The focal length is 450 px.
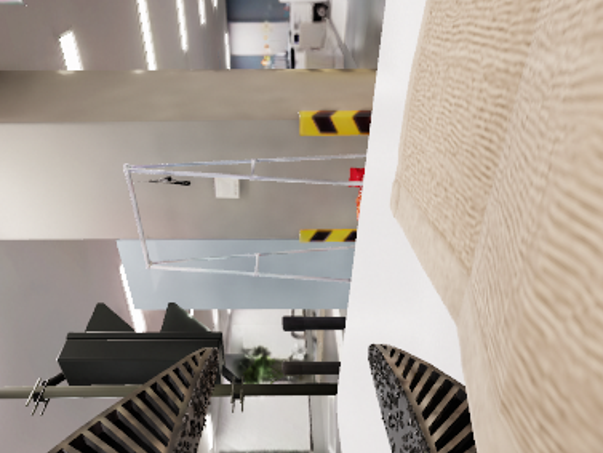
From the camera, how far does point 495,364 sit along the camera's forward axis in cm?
7.9

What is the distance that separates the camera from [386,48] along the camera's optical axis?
0.392 meters

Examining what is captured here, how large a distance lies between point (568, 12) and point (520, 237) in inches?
1.42

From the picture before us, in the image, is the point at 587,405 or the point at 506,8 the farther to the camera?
the point at 506,8

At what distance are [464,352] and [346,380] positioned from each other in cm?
55.2

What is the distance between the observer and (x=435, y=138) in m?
0.148

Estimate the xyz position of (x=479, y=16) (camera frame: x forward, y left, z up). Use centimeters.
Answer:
(12.1, -4.7, 5.6)

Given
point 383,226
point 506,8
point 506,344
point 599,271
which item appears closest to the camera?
point 599,271

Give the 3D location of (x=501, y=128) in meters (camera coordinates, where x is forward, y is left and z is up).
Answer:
(0.105, -0.045, 0.022)

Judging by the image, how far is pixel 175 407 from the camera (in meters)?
0.105

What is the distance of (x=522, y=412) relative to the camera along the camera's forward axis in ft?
0.218

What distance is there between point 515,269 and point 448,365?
8.01 inches

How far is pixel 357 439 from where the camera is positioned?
544 mm

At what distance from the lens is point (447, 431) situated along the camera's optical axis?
0.100 metres

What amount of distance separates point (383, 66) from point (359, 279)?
238mm

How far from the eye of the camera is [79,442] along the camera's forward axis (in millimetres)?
94

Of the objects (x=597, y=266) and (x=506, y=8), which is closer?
(x=597, y=266)

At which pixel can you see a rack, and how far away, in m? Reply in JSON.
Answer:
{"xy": [130, 170], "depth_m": 1.878}
